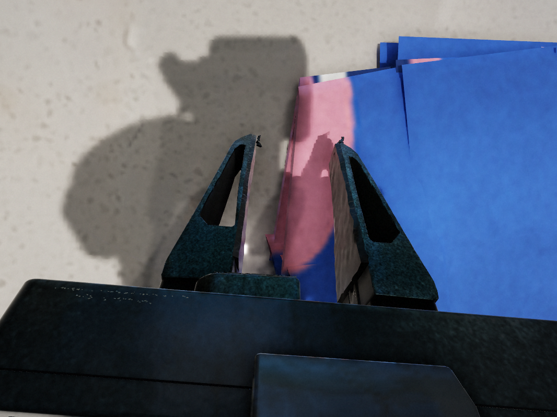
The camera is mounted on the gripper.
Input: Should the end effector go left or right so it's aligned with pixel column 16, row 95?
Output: left
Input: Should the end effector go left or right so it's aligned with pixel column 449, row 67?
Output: right
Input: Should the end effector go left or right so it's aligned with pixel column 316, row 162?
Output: right
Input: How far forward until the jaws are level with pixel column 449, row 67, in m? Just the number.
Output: 0.038
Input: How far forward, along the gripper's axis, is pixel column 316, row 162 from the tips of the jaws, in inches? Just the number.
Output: 0.5
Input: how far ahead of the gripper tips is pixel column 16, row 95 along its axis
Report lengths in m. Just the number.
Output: 0.024
